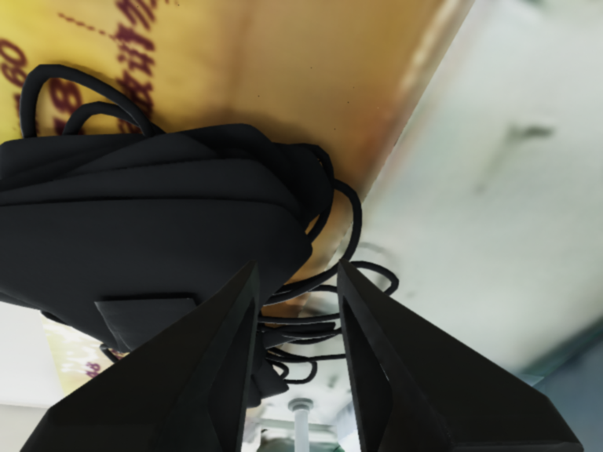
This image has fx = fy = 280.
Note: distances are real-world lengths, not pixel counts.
Point (370, 283) and point (337, 21) are one hundred two millimetres apart.
Comparing point (218, 344) with point (445, 86), the nearer to the camera is point (218, 344).
The z-distance from the camera to the thread stand @ (302, 440) is two hundred ninety-two millimetres.
Point (476, 162) lies at roughly one hundred fifty-nine millimetres from the camera.
Of point (419, 170) and point (337, 21), the lower depth value goes to point (337, 21).
Point (584, 297) has a depth from the camera of two hundred thirty millimetres.
Point (370, 283) lies at roughly eighty-six millimetres from the camera.
Going straight from point (445, 86) to the thread stand @ (302, 440) covers three hundred thirty-eight millimetres.
